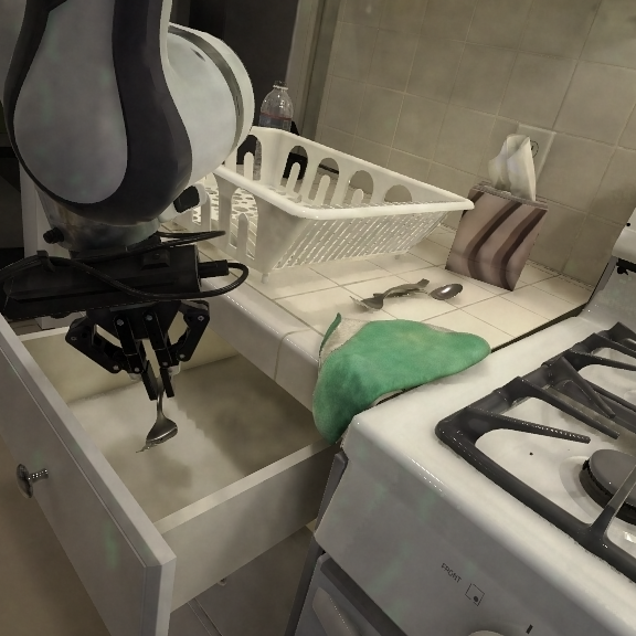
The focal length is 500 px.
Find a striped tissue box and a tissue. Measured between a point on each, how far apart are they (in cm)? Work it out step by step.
Striped tissue box: pixel (493, 250), depth ≈ 74.8 cm
Tissue: pixel (504, 171), depth ≈ 75.6 cm
Gap across the image ≈ 12.0 cm
Depth gap = 75.6 − 74.8 = 0.8 cm
Straight-line distance = √(gap across the image² + depth gap²) = √(12.0² + 0.8²) = 12.0 cm
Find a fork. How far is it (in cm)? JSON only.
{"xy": [163, 433], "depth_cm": 46.5}
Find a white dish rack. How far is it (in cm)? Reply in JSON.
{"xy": [279, 224], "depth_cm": 53.1}
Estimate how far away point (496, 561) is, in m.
0.322
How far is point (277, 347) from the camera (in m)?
0.496
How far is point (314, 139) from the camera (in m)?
1.268
